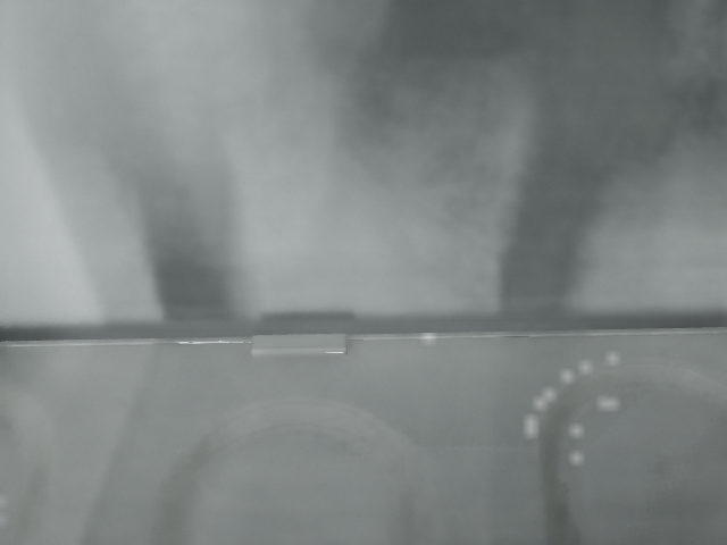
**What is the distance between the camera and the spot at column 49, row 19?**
17.7 cm.

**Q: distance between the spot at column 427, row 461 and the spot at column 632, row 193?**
7.9 cm.

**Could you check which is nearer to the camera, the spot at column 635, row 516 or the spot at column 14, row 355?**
The spot at column 635, row 516.

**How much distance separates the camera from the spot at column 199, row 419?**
19.9 cm.

